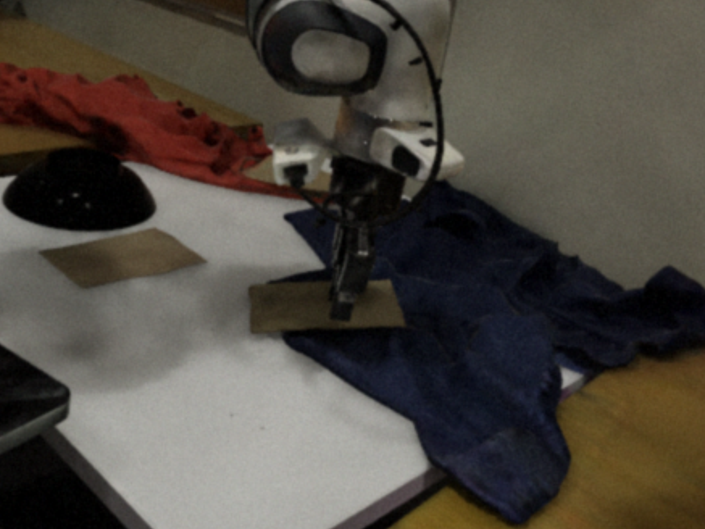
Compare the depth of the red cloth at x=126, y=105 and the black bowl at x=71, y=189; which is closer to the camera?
The black bowl.
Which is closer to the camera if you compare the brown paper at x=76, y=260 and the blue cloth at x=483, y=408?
The blue cloth.
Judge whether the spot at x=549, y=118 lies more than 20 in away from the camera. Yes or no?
Yes.
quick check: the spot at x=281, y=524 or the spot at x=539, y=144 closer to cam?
The spot at x=281, y=524.
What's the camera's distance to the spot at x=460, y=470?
Roughly 29.1 in.
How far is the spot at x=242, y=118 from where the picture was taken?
Roughly 65.2 in.
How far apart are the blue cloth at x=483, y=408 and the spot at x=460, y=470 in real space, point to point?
Roughly 4.7 in.
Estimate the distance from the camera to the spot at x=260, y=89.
Roughly 64.8 in.
